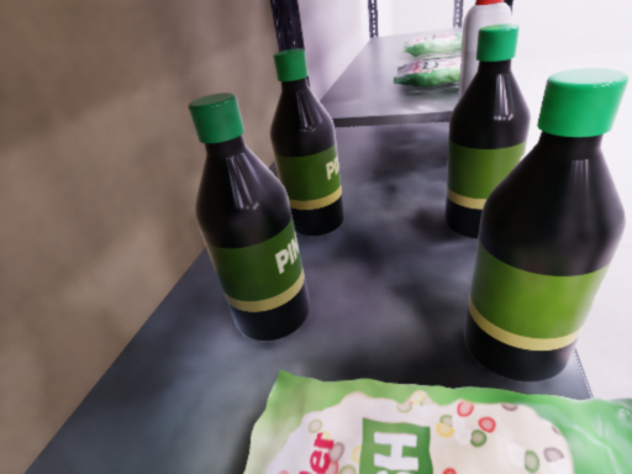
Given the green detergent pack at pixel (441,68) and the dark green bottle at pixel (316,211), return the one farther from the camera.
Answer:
green detergent pack
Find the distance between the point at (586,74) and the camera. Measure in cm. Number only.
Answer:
17.6
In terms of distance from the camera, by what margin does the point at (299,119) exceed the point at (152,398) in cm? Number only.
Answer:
8.0
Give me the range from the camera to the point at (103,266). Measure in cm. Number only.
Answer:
33.2
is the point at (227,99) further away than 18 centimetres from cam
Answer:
Yes.
